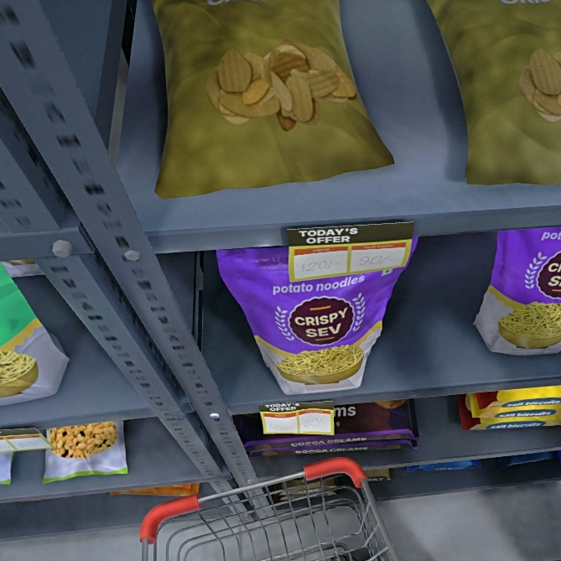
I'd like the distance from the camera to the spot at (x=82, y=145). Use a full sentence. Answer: As far as I can tell, the spot at (x=82, y=145) is 37.8 cm from the camera.
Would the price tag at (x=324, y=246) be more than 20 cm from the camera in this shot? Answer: yes
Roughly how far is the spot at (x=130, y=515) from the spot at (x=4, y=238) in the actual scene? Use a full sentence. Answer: The distance from the spot at (x=130, y=515) to the spot at (x=4, y=238) is 114.5 cm.
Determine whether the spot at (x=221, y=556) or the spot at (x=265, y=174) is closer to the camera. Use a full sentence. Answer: Of the spot at (x=221, y=556) and the spot at (x=265, y=174), the shallower in depth is the spot at (x=265, y=174).
